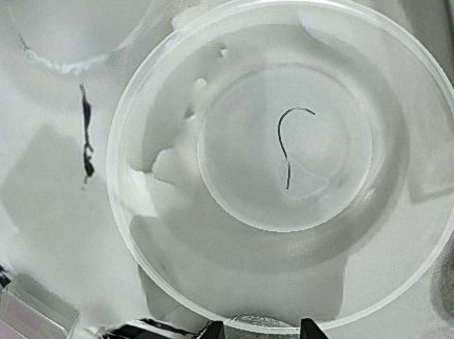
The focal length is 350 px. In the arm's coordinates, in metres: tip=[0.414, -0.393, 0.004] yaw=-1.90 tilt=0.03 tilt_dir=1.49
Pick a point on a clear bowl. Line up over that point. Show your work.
Clear bowl: pixel (395, 186)
Where the gripper would land: (263, 242)
Offset right in the picture ≈ 0.055 m
Offset up in the picture ≈ 0.030 m
Picture right, in the arm's axes = (cos(yaw), sin(yaw)) = (cos(-1.90), sin(-1.90)) = (-0.323, -0.946)
Picture up, in the arm's axes = (-sin(yaw), cos(yaw)) = (0.946, -0.323)
Move = offset right × picture right + offset up × picture up = 0.055 × (-0.323, -0.946) + 0.030 × (0.946, -0.323) = (0.011, -0.062) m
Goal = tip + move = (0.414, -0.393) + (0.011, -0.062) = (0.425, -0.455) m
Distance to move = √(0.011² + (-0.062)²) = 0.063 m
Lined up before moving (within 0.02 m)? 0.063 ≥ 0.02, so no
